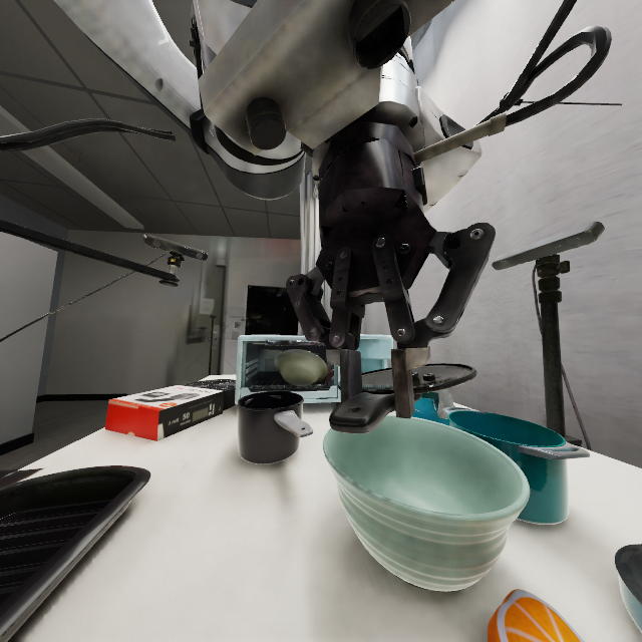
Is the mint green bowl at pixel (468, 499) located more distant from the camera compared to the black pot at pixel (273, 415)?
no
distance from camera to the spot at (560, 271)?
roughly 0.426 m
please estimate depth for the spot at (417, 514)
roughly 0.121 m
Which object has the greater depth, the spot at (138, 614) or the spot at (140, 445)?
the spot at (140, 445)
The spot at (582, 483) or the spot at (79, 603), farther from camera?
the spot at (582, 483)
